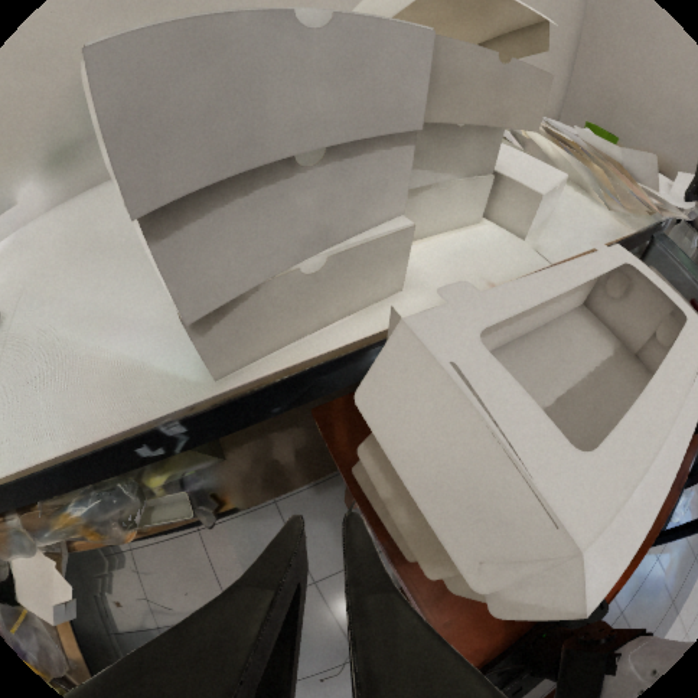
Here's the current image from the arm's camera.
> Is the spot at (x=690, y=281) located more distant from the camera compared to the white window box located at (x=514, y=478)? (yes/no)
yes
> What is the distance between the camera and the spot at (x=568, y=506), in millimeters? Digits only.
77
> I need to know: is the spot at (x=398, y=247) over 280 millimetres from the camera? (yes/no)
no
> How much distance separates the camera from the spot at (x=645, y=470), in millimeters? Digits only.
78
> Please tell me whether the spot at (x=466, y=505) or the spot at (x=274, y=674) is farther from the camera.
spot at (x=466, y=505)
